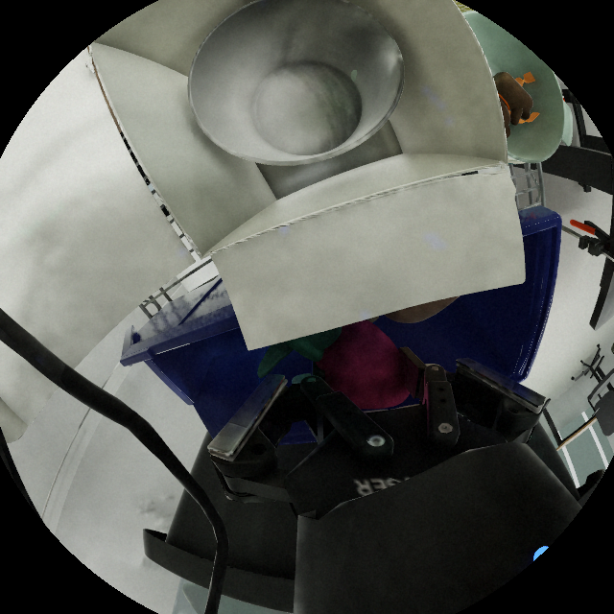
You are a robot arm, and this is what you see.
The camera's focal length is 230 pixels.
- How far is pixel x=162, y=93 from me, looking through this camera?
A: 11.7 centimetres B: 7.2 centimetres C: 18.7 centimetres D: 4.5 centimetres
- B
- Please give distance of the grey tub at x=292, y=77 from pixel x=295, y=431.
A: 29.3 centimetres B: 15.7 centimetres
- A
- How far does pixel x=266, y=447 sit from pixel x=97, y=275?
A: 4.9 centimetres B: 8.6 centimetres C: 2.8 centimetres D: 1.6 centimetres
- B
- whats closer to the camera the grey tub at x=292, y=77 or pixel x=472, y=282
A: the grey tub at x=292, y=77 B: pixel x=472, y=282
- B
- Would you say pixel x=266, y=447 is behind pixel x=415, y=366, depth-wise, from the camera's view?
A: Yes B: No
- B
